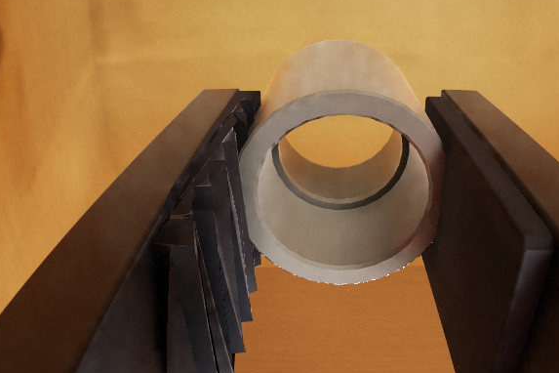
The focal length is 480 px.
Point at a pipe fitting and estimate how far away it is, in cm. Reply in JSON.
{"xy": [340, 228], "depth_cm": 8.4}
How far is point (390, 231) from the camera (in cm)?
7.8
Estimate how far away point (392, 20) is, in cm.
20.0
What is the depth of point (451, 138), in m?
0.06
